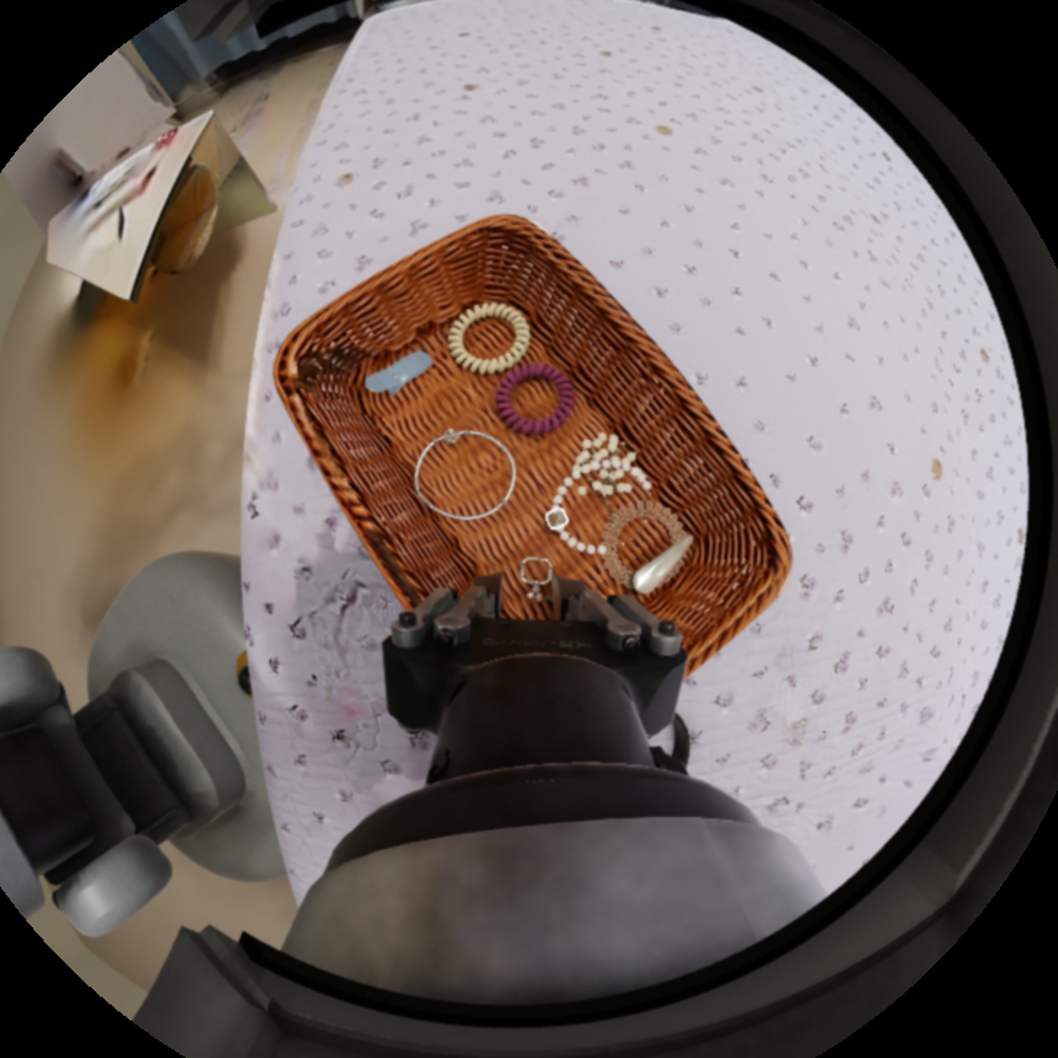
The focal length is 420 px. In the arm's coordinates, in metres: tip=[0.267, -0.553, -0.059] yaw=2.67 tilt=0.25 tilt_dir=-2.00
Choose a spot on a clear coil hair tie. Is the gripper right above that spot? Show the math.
Clear coil hair tie: pixel (611, 562)
Going straight down, the gripper lands at: (525, 575)
Error right in the image ≈ 0.052 m
Error up in the image ≈ 0.010 m
Image right, in the arm's axes = (cos(yaw), sin(yaw)) = (cos(2.67), sin(2.67)) = (-0.891, 0.454)
Image up, in the arm's axes = (-sin(yaw), cos(yaw)) = (-0.454, -0.891)
Move = error right · image right + error up · image up = 0.052 · (-0.891, 0.454) + 0.010 · (-0.454, -0.891) = (-0.051, 0.015) m
Goal = tip + move = (0.267, -0.553) + (-0.051, 0.015) = (0.216, -0.538) m
Distance to move = √((-0.051)² + 0.015²) = 0.053 m
Lined up (within 0.02 m)? 0.053 ≥ 0.02, so no
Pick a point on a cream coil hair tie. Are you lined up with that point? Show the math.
Cream coil hair tie: pixel (495, 308)
Going straight down, the gripper lands at: (525, 575)
Error right in the image ≈ -0.027 m
Error up in the image ≈ 0.181 m
Image right, in the arm's axes = (cos(yaw), sin(yaw)) = (cos(2.67), sin(2.67)) = (-0.891, 0.454)
Image up, in the arm's axes = (-sin(yaw), cos(yaw)) = (-0.454, -0.891)
Move = error right · image right + error up · image up = -0.027 · (-0.891, 0.454) + 0.181 · (-0.454, -0.891) = (-0.058, -0.174) m
Goal = tip + move = (0.267, -0.553) + (-0.058, -0.174) = (0.209, -0.727) m
Distance to move = √((-0.058)² + (-0.174)²) = 0.183 m
Lined up (within 0.02 m)? 0.183 ≥ 0.02, so no
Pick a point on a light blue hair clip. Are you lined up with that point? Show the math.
Light blue hair clip: pixel (394, 373)
Going straight down, the gripper lands at: (525, 575)
Error right in the image ≈ -0.090 m
Error up in the image ≈ 0.125 m
Image right, in the arm's axes = (cos(yaw), sin(yaw)) = (cos(2.67), sin(2.67)) = (-0.891, 0.454)
Image up, in the arm's axes = (-sin(yaw), cos(yaw)) = (-0.454, -0.891)
Move = error right · image right + error up · image up = -0.090 · (-0.891, 0.454) + 0.125 · (-0.454, -0.891) = (0.023, -0.152) m
Goal = tip + move = (0.267, -0.553) + (0.023, -0.152) = (0.290, -0.705) m
Distance to move = √(0.023² + (-0.152)²) = 0.154 m
Lined up (within 0.02 m)? 0.154 ≥ 0.02, so no
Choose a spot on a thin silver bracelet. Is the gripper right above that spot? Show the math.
Thin silver bracelet: pixel (456, 436)
Going straight down, the gripper lands at: (525, 575)
Error right in the image ≈ -0.046 m
Error up in the image ≈ 0.084 m
Image right, in the arm's axes = (cos(yaw), sin(yaw)) = (cos(2.67), sin(2.67)) = (-0.891, 0.454)
Image up, in the arm's axes = (-sin(yaw), cos(yaw)) = (-0.454, -0.891)
Move = error right · image right + error up · image up = -0.046 · (-0.891, 0.454) + 0.084 · (-0.454, -0.891) = (0.003, -0.096) m
Goal = tip + move = (0.267, -0.553) + (0.003, -0.096) = (0.270, -0.649) m
Distance to move = √(0.003² + (-0.096)²) = 0.096 m
Lined up (within 0.02 m)? 0.096 ≥ 0.02, so no
